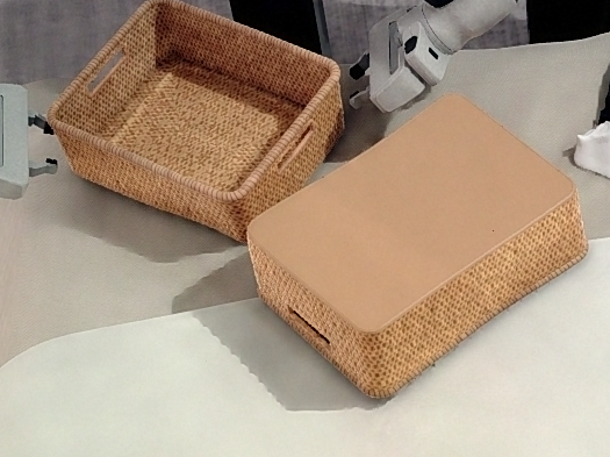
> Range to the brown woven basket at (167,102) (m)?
3.25
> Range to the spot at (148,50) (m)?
3.27
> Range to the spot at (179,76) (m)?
3.29
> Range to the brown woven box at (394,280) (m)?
2.79
